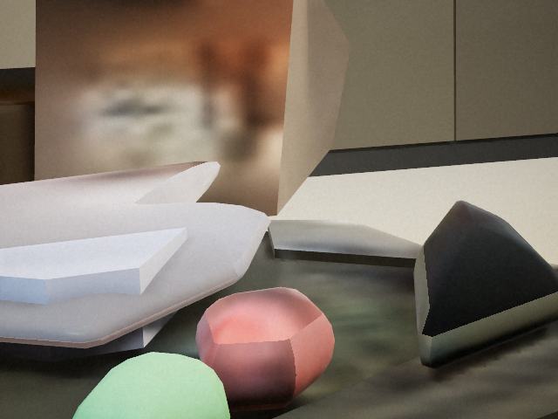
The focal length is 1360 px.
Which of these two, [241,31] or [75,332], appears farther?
[241,31]

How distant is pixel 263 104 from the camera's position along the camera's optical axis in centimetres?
80.3

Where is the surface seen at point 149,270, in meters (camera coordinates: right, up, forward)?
(-0.040, -0.019, 0.419)

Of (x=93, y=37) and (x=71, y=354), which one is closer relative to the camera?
(x=71, y=354)

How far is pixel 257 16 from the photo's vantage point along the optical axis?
79.2 centimetres

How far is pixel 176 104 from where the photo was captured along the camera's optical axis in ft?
2.583

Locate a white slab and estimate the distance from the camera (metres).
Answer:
(82, 298), 0.398 metres

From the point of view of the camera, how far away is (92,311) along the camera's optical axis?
15.34 inches

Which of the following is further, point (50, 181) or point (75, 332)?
point (50, 181)

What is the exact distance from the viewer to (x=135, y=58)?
0.775 m

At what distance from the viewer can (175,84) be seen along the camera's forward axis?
78.5 centimetres

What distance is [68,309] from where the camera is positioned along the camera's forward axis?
15.43 inches

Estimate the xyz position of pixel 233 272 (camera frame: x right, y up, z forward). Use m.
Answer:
(-0.015, -0.021, 0.449)

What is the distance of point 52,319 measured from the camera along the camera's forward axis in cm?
38.7

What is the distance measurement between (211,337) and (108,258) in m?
0.084

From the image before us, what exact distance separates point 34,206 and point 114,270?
141 mm

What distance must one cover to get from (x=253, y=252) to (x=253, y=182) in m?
0.330

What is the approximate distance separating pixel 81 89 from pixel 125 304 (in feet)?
1.273
